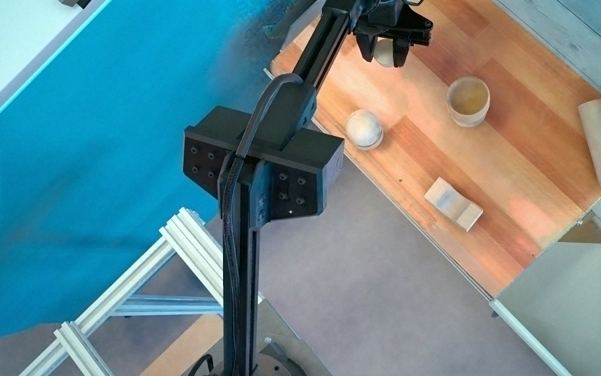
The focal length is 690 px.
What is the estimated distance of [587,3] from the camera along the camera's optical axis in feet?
2.092

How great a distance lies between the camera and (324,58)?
1.722 feet

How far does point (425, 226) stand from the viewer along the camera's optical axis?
31.20 inches

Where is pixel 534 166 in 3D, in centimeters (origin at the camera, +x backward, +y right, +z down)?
(-77.6, 26.4, -2.4)

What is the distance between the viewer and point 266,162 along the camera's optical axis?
449 mm

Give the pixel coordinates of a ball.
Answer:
(368, 128)

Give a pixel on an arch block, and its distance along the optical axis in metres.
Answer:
(464,217), 0.755 metres

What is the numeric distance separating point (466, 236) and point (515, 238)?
0.176ft

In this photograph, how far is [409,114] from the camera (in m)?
0.819

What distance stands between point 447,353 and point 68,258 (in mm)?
697

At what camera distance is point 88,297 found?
4.189ft

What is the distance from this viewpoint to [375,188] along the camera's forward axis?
1361 mm

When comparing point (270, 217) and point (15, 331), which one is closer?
point (270, 217)

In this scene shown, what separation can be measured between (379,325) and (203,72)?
2.112 ft

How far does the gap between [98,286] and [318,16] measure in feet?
2.283

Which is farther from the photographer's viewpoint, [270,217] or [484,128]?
[484,128]

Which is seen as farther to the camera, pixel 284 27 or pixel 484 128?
pixel 284 27

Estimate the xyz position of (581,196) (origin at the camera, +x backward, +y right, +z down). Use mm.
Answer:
(-759, 310, 9)

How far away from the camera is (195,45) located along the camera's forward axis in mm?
857
